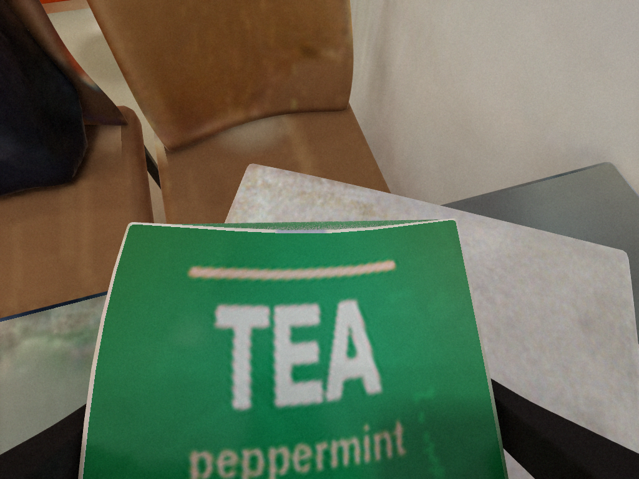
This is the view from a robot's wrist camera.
1. What's the camera's distance to the point at x=321, y=458? Answer in a sentence.
I'd estimate 6.5 cm.
2. Is the gap between the camera and the point at x=408, y=348 smaller than 10 cm?
Yes
3. dist the point at x=408, y=348 to the point at x=453, y=471? Tell me briefly.
About 2.4 cm.
